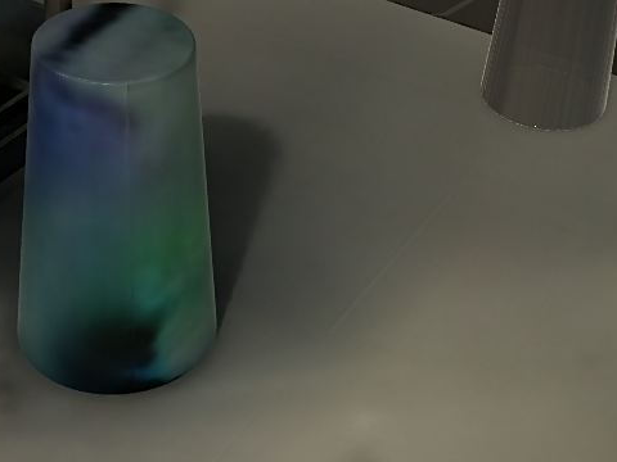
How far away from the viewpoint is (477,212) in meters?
0.649

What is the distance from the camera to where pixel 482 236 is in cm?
63.4

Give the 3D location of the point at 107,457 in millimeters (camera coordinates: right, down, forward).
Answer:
(-75, 85, 510)

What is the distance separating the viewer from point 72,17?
0.499m

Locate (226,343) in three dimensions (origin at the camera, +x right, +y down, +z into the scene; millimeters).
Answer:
(-34, 47, 565)

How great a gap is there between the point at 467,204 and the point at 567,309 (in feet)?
0.274

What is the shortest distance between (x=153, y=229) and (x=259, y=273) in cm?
10.9

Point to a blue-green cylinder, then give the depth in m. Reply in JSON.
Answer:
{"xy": [122, 272], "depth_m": 0.505}

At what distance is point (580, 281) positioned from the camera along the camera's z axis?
612 mm

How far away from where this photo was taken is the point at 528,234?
638 mm

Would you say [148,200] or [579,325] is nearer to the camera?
[148,200]

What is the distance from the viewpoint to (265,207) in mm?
642

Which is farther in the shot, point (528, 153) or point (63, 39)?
point (528, 153)

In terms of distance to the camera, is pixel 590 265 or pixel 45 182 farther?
pixel 590 265

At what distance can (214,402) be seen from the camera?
1.761 ft

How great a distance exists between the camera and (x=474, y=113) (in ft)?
2.361

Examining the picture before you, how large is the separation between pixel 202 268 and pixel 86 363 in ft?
0.190

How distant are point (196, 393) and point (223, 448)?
32 millimetres
